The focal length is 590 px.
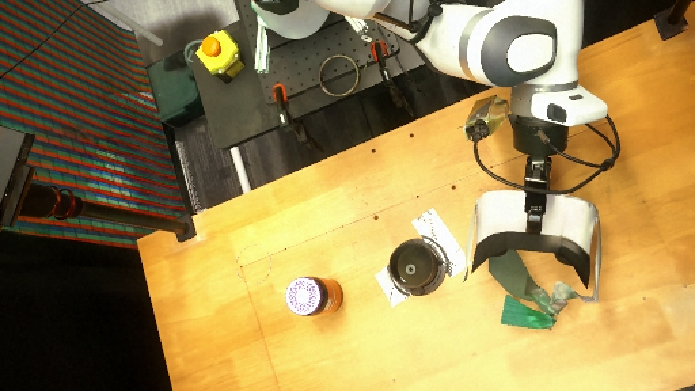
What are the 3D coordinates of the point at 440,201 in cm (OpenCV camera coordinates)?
(17.4, 1.1, 111.2)

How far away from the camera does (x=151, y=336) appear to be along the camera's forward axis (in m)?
1.409

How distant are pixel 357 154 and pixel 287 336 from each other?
383mm

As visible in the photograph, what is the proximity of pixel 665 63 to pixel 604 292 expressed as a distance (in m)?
0.413

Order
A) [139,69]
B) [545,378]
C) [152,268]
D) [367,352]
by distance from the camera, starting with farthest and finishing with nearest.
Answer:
1. [139,69]
2. [152,268]
3. [367,352]
4. [545,378]

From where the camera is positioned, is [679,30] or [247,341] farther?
[247,341]

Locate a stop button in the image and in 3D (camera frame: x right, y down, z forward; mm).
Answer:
[216,46], at (-271, -308, 1229)

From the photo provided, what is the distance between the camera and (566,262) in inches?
36.45

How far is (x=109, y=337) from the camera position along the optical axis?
4.187ft

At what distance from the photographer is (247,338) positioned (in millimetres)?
1184

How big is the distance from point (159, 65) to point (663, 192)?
71.60 inches

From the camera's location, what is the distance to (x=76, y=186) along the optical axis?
1.592m

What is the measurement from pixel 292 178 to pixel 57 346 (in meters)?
0.552

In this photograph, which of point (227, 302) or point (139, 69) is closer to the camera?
point (227, 302)

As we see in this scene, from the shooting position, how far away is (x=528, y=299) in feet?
3.376

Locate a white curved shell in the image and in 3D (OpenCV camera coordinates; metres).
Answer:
(502,212), at (0.236, 0.026, 0.899)

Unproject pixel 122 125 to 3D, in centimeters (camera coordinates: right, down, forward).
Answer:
(-74.0, -23.0, 195.5)

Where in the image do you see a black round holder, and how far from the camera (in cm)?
(436, 255), 108.8 cm

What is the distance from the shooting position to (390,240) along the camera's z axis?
1129 mm

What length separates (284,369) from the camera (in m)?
1.151

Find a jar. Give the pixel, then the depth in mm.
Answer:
[331,304], 1071 mm
